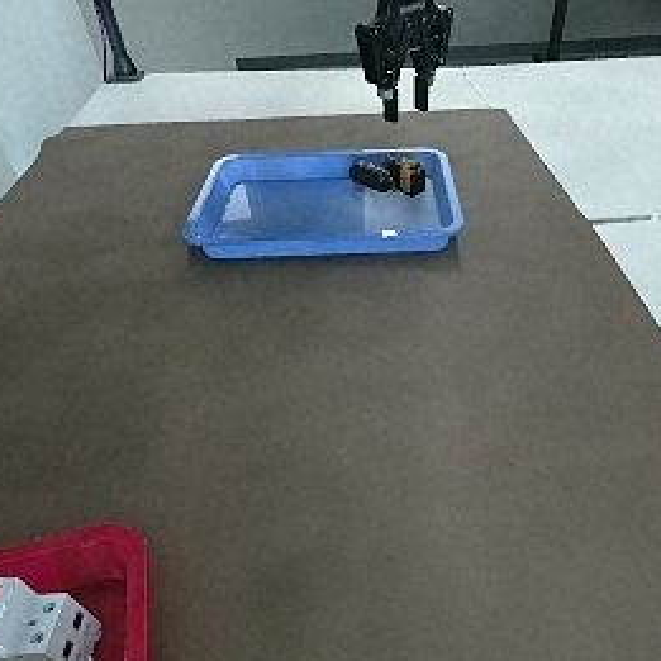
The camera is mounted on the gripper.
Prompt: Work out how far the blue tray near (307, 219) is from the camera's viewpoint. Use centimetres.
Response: 76.5

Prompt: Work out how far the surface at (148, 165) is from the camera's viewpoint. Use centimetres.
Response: 96.1

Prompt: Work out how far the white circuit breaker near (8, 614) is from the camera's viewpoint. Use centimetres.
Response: 29.2

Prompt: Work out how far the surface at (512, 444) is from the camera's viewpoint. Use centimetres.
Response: 42.3

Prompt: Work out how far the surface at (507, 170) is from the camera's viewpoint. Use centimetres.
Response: 85.5

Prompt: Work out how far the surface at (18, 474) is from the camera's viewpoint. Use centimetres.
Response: 46.4

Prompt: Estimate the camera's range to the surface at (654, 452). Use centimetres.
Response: 39.5

